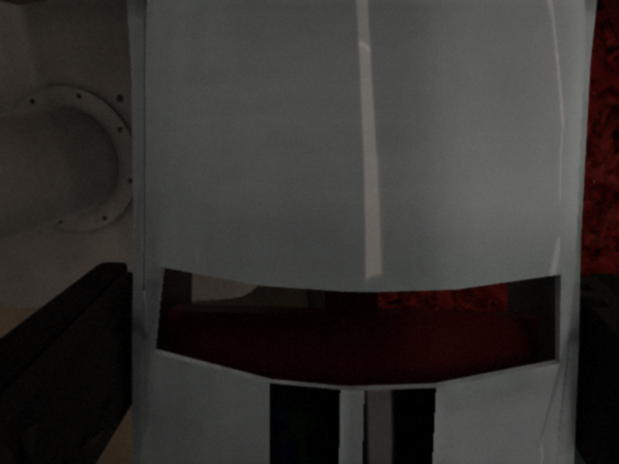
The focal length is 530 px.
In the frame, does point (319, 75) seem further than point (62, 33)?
No

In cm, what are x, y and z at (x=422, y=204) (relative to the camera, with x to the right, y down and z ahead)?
(0.9, -0.2, 4.4)

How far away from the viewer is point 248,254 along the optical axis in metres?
0.045

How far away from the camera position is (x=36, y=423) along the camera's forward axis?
43mm

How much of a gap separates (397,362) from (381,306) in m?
0.375

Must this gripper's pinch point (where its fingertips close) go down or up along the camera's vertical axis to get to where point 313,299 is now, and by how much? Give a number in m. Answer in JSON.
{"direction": "down", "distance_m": 0.035}

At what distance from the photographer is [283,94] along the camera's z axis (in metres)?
0.043

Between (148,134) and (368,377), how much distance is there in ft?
0.117

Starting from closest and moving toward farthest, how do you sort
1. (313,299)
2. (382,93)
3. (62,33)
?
(382,93)
(313,299)
(62,33)

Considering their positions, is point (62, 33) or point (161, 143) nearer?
point (161, 143)

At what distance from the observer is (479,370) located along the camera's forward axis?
60 mm

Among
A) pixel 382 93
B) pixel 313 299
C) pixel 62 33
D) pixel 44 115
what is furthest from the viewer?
pixel 62 33

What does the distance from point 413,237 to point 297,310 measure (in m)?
0.022

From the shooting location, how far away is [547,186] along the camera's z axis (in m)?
0.044

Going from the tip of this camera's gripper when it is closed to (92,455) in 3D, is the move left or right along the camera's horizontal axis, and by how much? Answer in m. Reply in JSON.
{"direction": "left", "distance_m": 0.028}

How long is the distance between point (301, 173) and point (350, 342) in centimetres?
2.4

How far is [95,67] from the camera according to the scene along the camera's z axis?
0.876m

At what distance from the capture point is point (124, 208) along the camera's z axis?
3.035ft

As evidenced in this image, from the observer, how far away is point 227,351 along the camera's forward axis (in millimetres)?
61

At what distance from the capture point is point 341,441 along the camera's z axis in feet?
0.178

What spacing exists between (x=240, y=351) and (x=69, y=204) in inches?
32.30

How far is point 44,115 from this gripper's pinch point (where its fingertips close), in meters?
0.857

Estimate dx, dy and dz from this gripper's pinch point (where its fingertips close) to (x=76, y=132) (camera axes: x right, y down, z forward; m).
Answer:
(-0.364, -0.165, 0.750)

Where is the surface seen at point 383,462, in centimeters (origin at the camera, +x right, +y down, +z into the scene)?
(0.8, 2.4, 5.5)

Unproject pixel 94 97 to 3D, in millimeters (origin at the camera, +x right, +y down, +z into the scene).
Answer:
(-357, -224, 880)

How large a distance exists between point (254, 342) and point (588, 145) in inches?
15.21
